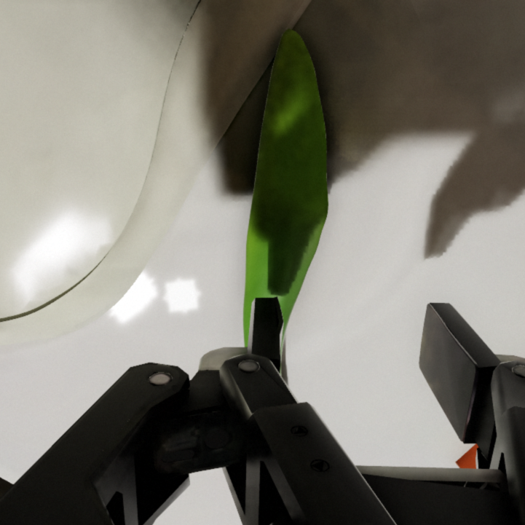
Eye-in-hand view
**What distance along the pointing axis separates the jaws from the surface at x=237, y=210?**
Approx. 33 mm.

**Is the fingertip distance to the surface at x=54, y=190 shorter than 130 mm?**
Yes.

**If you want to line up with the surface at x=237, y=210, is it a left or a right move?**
Left.

